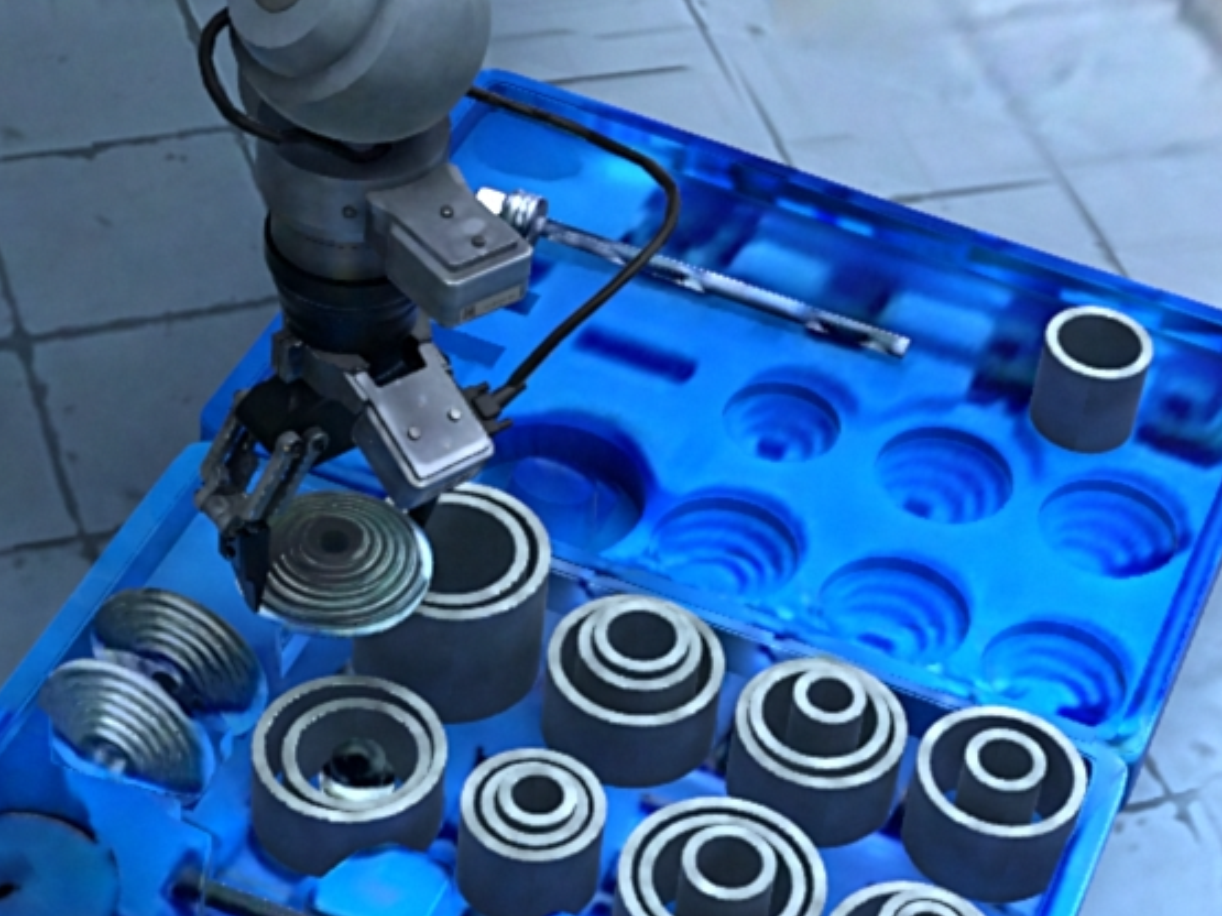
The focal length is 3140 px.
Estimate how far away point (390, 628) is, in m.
1.424
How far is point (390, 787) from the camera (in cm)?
140.9
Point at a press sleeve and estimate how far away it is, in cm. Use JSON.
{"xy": [271, 813], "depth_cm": 137.1}
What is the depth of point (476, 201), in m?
1.202
